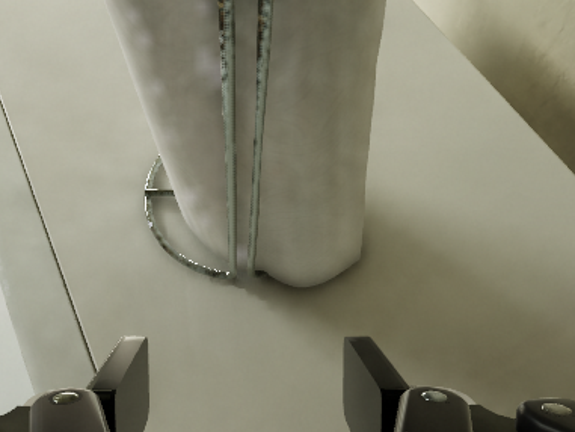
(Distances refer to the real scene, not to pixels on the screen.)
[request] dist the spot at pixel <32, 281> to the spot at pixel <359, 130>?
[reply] 230 mm
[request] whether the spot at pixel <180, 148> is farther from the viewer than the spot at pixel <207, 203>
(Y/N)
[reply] N
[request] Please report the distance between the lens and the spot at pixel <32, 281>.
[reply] 342 mm
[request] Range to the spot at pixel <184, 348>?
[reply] 330 mm
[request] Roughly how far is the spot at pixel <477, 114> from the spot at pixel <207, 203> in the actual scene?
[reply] 248 mm
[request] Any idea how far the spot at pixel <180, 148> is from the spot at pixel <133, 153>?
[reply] 166 mm
